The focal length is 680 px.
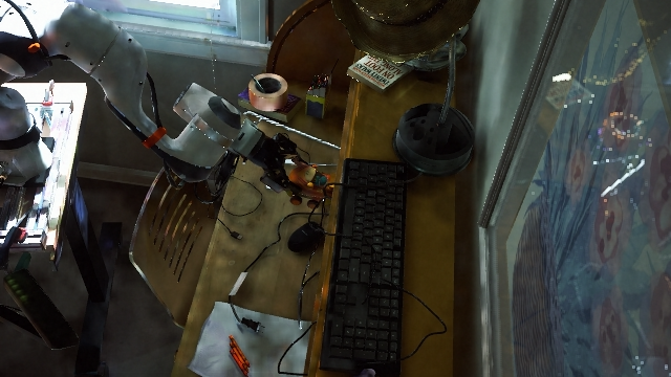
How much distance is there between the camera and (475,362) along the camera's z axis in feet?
3.88

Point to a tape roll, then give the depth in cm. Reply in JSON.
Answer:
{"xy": [280, 90], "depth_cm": 202.6}

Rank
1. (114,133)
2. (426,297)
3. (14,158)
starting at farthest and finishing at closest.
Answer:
(114,133) > (14,158) > (426,297)

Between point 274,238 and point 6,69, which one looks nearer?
point 6,69

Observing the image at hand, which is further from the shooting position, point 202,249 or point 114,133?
point 114,133

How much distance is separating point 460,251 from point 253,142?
50.6cm

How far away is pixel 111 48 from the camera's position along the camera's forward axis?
4.176 ft

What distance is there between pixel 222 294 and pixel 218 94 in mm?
937

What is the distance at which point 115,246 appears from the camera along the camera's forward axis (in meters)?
2.47

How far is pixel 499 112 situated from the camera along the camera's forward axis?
50.16 inches

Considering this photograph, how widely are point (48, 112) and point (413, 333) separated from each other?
1358mm

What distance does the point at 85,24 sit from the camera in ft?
4.12

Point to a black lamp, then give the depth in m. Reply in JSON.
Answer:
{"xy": [421, 142], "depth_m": 1.355}

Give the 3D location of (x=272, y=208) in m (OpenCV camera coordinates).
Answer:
(-0.171, 0.055, 1.841)

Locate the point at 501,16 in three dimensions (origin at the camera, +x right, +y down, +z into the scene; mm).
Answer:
(338, -350, 1388)

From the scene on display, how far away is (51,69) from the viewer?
2.38 m

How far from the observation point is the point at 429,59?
154.9cm

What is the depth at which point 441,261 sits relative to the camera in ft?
4.10

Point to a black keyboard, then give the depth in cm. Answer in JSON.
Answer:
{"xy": [341, 345], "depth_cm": 111.0}

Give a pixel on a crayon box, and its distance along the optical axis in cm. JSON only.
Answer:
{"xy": [321, 97], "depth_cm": 202.3}

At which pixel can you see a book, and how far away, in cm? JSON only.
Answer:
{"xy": [371, 68], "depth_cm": 157.3}

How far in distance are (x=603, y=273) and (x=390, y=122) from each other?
3.028 feet
